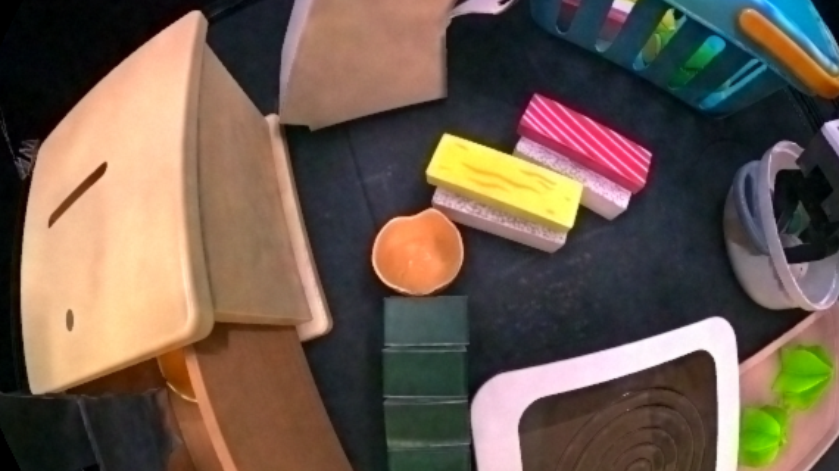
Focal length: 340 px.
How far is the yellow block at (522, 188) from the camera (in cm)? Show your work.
True span ≈ 7.4 cm
Endpoints: (432, 155), (576, 209)
Apparent span = √((576 − 432)² + (209 − 155)²) = 154 px
Depth = focal length × true span ÷ apparent span = 340 × 7.4 ÷ 154 = 16.3 cm
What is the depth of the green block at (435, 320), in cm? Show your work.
True span ≈ 3.5 cm
Endpoints: (384, 320), (467, 320)
Apparent span = 467 − 384 = 83 px
Depth = focal length × true span ÷ apparent span = 340 × 3.5 ÷ 83 = 14.3 cm
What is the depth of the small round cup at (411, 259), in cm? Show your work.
True span ≈ 4.3 cm
Endpoints: (387, 284), (450, 221)
Apparent span = √((450 − 387)² + (284 − 221)²) = 89 px
Depth = focal length × true span ÷ apparent span = 340 × 4.3 ÷ 89 = 16.4 cm
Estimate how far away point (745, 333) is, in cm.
16.5
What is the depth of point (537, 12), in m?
0.208
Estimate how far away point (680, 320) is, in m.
0.170
